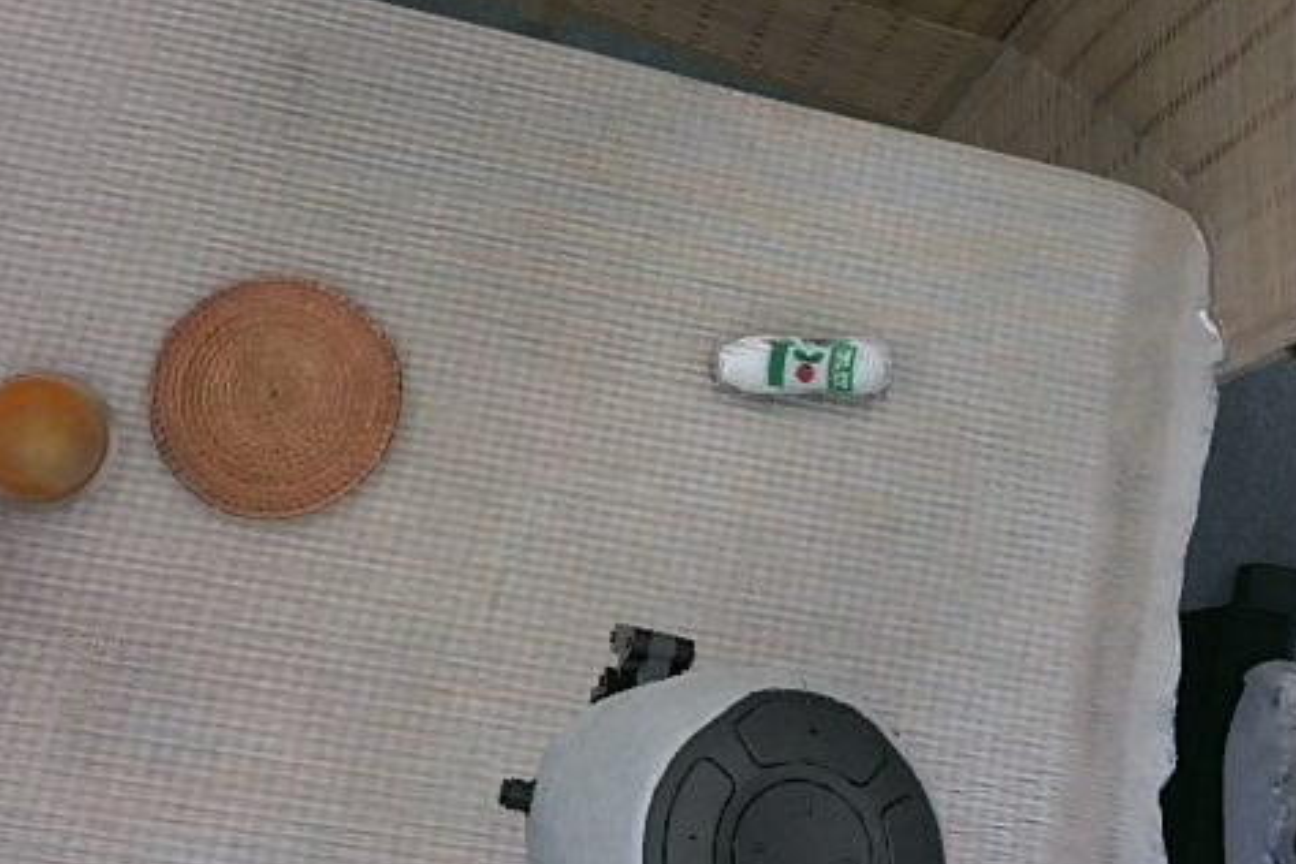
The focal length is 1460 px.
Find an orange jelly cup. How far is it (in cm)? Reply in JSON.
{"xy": [53, 463], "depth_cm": 87.1}
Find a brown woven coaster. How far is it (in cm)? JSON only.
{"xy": [282, 425], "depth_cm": 93.8}
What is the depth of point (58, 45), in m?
0.98
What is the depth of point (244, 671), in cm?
90.2
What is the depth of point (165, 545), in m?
0.91
